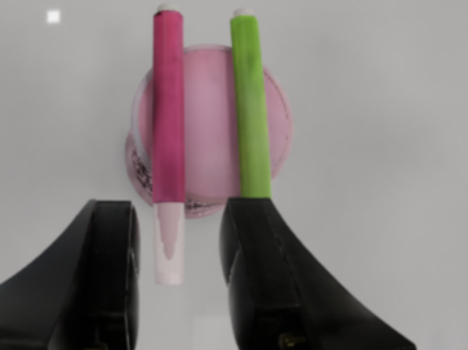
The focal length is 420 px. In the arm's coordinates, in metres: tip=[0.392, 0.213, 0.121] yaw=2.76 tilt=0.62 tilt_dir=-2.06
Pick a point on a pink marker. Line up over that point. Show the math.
Pink marker: pixel (161, 129)
Spot straight below the gripper: (163, 228)
Error right in the picture ≈ 0.000 m
Error up in the picture ≈ 0.043 m
Picture right, in the arm's axes = (cos(yaw), sin(yaw)) = (cos(2.76), sin(2.76)) = (-0.928, 0.372)
Picture up, in the arm's axes = (-sin(yaw), cos(yaw)) = (-0.372, -0.928)
Move = error right * picture right + error up * picture up = 0.000 * (-0.928, 0.372) + 0.043 * (-0.372, -0.928) = (-0.016, -0.040) m
New position = tip + move = (0.392, 0.213) + (-0.016, -0.040) = (0.376, 0.173) m
Length of the move = sqrt((-0.016)^2 + (-0.040)^2) = 0.043 m
Already lined up (within 0.02 m)? 0.043 >= 0.02, so no
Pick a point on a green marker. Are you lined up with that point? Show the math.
Green marker: pixel (257, 164)
Spot straight below the gripper: (163, 228)
Error right in the picture ≈ 0.042 m
Error up in the picture ≈ 0.028 m
Picture right, in the arm's axes = (cos(yaw), sin(yaw)) = (cos(2.76), sin(2.76)) = (-0.928, 0.372)
Picture up, in the arm's axes = (-sin(yaw), cos(yaw)) = (-0.372, -0.928)
Move = error right * picture right + error up * picture up = 0.042 * (-0.928, 0.372) + 0.028 * (-0.372, -0.928) = (-0.049, -0.010) m
New position = tip + move = (0.392, 0.213) + (-0.049, -0.010) = (0.343, 0.203) m
Length of the move = sqrt((-0.049)^2 + (-0.010)^2) = 0.050 m
Lined up (within 0.02 m)? 0.050 >= 0.02, so no
